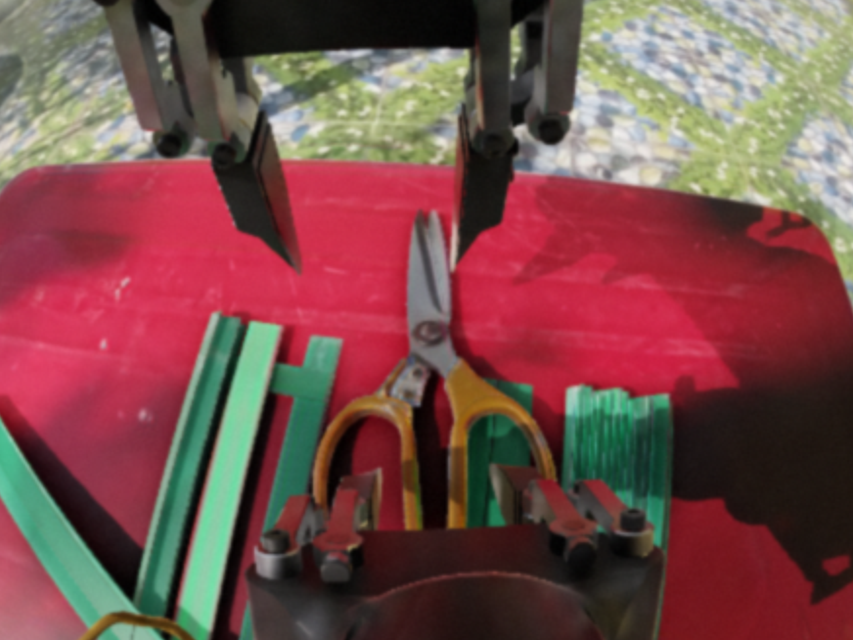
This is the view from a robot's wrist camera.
- Would moving the gripper 3 cm in its pointing direction leave it still before the light green strip at (227,476)?
Options: No | Yes
- No
- Find the left/right offset of the light green strip at (227,476) relative to the tips of the gripper.
Options: 9.3 cm to the left | 9.3 cm to the right
- 9.3 cm to the left
- What's the approach distance from the fingertips to the scissors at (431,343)?
Options: 3.8 cm | 8.4 cm
- 3.8 cm
- Which one is closer to the fingertips here, the surface at (613,321) or the surface at (61,263)?
Options: the surface at (613,321) | the surface at (61,263)
- the surface at (613,321)
- Am I to the right of the surface at (124,351), meaning I should slide left?
Options: No | Yes
- Yes
- What's the planar correction from the current tool axis to the scissors?
Options: 0.1 cm to the left, 5.2 cm down | 0.1 cm to the left, 5.2 cm up
- 0.1 cm to the left, 5.2 cm up
